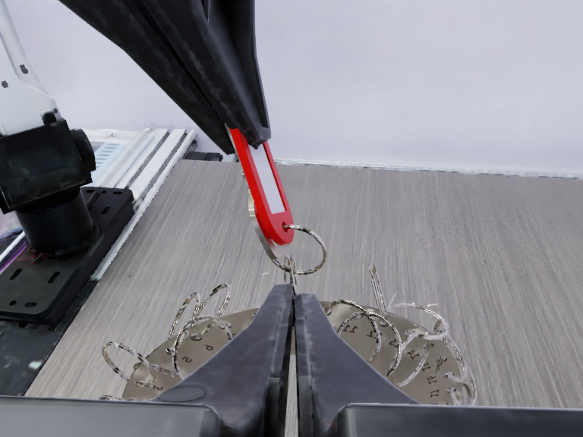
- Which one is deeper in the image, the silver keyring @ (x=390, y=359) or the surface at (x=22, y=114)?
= surface at (x=22, y=114)
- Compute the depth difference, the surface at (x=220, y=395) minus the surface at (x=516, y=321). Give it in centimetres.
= -35.4
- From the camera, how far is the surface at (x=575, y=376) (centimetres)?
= 37.6
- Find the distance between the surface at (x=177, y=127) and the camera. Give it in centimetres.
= 75.4
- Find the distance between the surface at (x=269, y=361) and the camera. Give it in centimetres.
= 8.6
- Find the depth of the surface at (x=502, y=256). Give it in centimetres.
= 49.3
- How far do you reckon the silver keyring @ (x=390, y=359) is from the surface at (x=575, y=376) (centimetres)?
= 28.7
